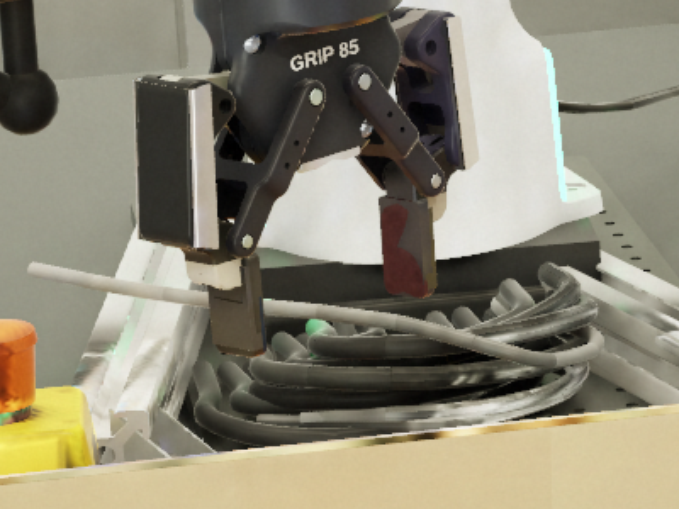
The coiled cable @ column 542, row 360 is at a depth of 6.0 ft.
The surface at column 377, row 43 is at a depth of 5.0 ft.
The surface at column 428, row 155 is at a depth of 5.0 ft.
